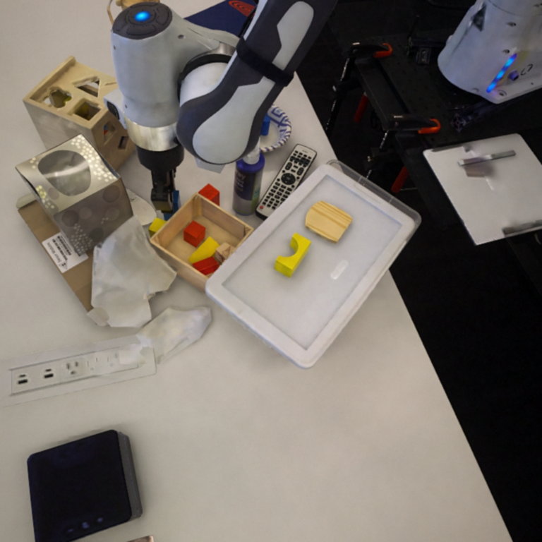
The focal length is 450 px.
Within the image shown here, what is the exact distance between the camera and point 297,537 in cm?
63.5

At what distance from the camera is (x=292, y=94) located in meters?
1.057

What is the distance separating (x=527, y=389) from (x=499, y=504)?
1.340ft

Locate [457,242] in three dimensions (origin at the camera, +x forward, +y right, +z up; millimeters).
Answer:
(1838, 769, 118)

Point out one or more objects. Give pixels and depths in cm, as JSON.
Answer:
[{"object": "red block", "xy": [197, 235], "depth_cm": 80.8}, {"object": "silver tissue box", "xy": [65, 177], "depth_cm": 66.0}, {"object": "black box", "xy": [99, 478], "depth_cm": 58.2}, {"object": "white crumpled sheet", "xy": [122, 288], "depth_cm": 71.3}]

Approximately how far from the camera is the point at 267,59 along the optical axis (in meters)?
0.457

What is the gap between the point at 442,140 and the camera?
0.813m

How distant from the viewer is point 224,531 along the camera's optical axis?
0.629 m

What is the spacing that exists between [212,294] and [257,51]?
0.340m

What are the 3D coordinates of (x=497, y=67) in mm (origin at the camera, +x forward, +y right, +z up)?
(784, 398, 357)

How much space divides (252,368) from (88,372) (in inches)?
10.26

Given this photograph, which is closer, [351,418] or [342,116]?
[351,418]

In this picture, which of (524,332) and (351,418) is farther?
(524,332)

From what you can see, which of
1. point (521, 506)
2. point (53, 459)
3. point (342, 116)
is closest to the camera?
point (53, 459)

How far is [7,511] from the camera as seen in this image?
24.12 inches

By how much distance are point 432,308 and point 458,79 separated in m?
1.023

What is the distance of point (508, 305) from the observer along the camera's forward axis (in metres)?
1.723

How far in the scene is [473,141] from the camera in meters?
0.830
